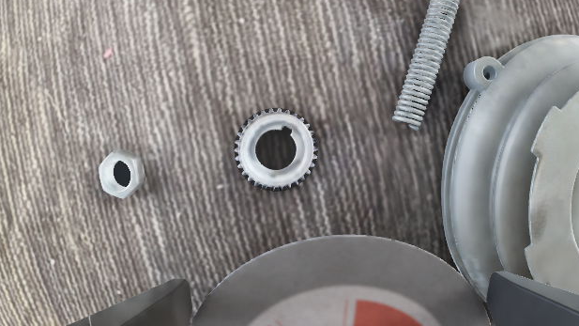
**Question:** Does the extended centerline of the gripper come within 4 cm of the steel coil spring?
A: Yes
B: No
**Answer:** B

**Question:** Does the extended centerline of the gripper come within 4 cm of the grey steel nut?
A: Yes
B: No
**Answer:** B

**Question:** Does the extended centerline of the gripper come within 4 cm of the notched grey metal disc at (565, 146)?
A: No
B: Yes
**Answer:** A

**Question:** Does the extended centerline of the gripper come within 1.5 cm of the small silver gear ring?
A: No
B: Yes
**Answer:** A

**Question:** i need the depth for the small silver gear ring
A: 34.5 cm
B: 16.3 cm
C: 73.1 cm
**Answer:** B

